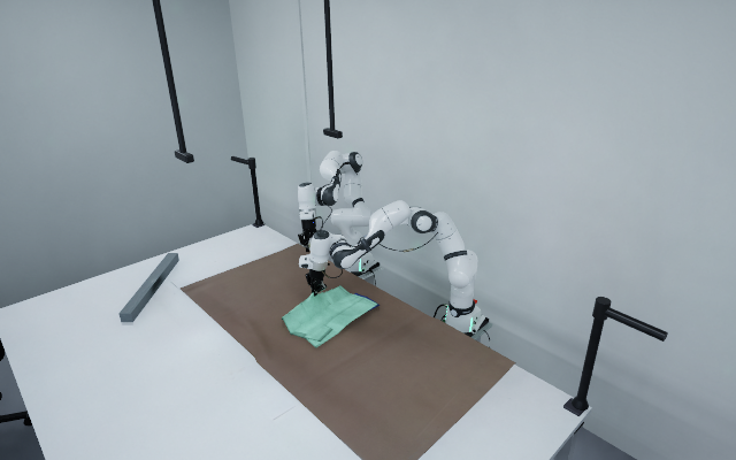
(1) Looking from the camera, how much further away is the point at (x=451, y=245) than the point at (x=320, y=392)?
Solution: The depth gap between the point at (x=320, y=392) and the farther point at (x=451, y=245) is 0.33 m.
(2) depth of the point at (x=354, y=380)
Solution: The point at (x=354, y=380) is at a depth of 1.98 m.
(3) how far is the point at (x=171, y=260) from the point at (x=451, y=245) in real life
Solution: Taking depth into account, the point at (x=451, y=245) and the point at (x=171, y=260) are 1.62 m apart.
(4) More than 2 m between the camera and the point at (x=267, y=280)?
Solution: Yep
(5) Quick one: depth of the point at (x=171, y=260)?
Solution: The z-distance from the camera to the point at (x=171, y=260) is 2.82 m.
(6) Give me the range from the camera to the point at (x=464, y=412).
Solution: The scene depth at the point at (x=464, y=412) is 1.82 m.
(7) Give me the depth of the point at (x=308, y=215).
Solution: The image puts the point at (x=308, y=215) at a depth of 2.46 m.
(8) The point at (x=464, y=412) from the point at (x=308, y=215), distance?
Solution: Going straight from the point at (x=464, y=412) to the point at (x=308, y=215) covers 1.19 m.
